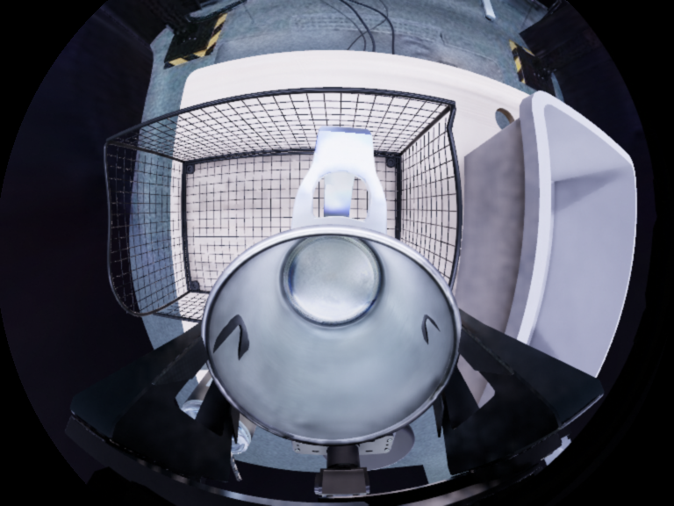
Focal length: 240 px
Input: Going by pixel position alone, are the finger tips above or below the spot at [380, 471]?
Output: above
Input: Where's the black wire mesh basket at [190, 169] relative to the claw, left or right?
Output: left
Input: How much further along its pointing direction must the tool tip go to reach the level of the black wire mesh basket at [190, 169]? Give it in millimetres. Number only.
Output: 250
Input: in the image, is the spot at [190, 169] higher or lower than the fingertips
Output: higher
